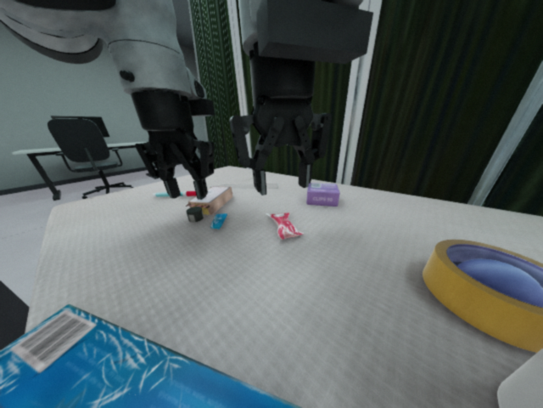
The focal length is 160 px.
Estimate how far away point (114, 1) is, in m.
0.17
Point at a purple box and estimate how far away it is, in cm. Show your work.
Position in the image: (330, 193)
Edges: (307, 193), (339, 195)
Span in the image = √((339 - 307)² + (195 - 193)²) = 32 px
Real span ≈ 7.1 cm
Distance from the camera = focal length · real span / span in the image = 160 · 7.1 / 32 = 35.5 cm
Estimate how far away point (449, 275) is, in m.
0.16
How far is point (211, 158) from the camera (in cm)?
27.8
